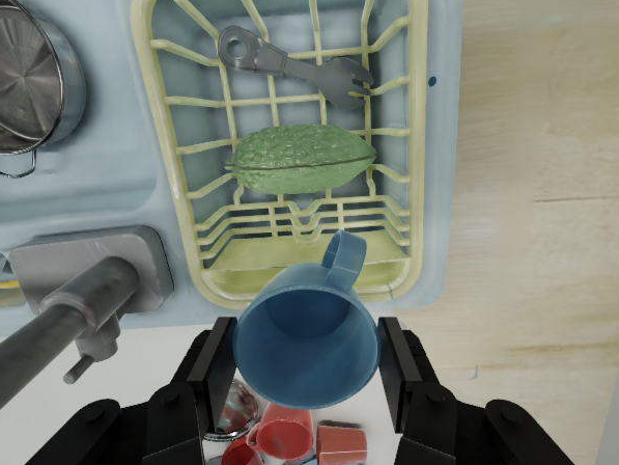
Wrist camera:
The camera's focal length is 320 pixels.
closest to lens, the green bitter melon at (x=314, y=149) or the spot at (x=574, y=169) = The green bitter melon at (x=314, y=149).
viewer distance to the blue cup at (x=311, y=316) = 169 mm.
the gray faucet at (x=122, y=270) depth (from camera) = 181 mm.
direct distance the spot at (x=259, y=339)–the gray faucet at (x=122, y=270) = 89 mm.
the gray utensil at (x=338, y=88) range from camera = 217 mm.
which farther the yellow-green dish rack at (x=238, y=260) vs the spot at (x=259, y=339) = The yellow-green dish rack at (x=238, y=260).
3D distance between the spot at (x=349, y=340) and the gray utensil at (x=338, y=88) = 160 mm.
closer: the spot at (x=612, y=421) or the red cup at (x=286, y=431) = The red cup at (x=286, y=431).
